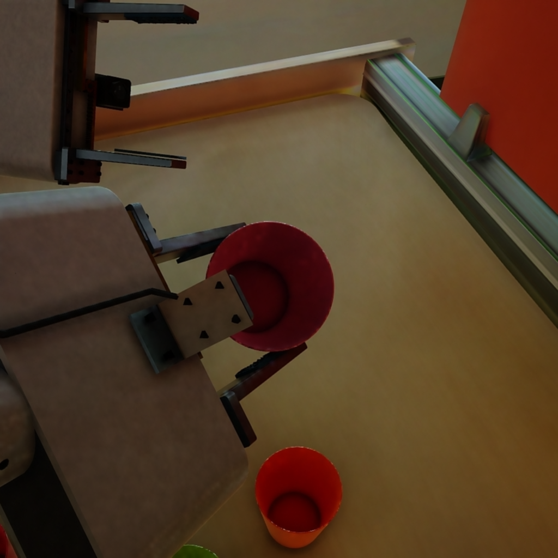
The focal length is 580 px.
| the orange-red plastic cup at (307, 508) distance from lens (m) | 0.572 |
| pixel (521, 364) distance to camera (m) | 0.691 |
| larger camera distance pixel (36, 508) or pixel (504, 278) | pixel (504, 278) |
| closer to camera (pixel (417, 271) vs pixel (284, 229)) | pixel (284, 229) |
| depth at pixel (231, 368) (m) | 0.675 |
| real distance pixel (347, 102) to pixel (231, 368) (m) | 0.586 |
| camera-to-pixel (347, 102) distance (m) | 1.040 |
